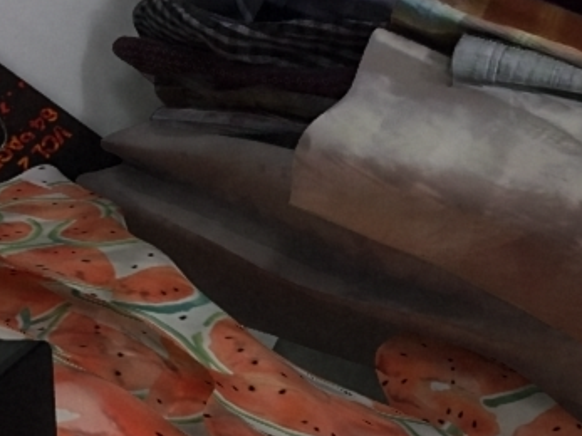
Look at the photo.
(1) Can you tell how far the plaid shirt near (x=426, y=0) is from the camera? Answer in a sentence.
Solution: The camera sees the plaid shirt near (x=426, y=0) at a depth of 42.6 cm.
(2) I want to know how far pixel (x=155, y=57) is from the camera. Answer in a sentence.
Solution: Seen from the camera, pixel (x=155, y=57) lies at a depth of 75.3 cm.
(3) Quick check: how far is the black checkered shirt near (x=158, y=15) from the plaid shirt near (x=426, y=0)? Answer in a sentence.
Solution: The actual distance between the black checkered shirt near (x=158, y=15) and the plaid shirt near (x=426, y=0) is close to 36.5 cm.
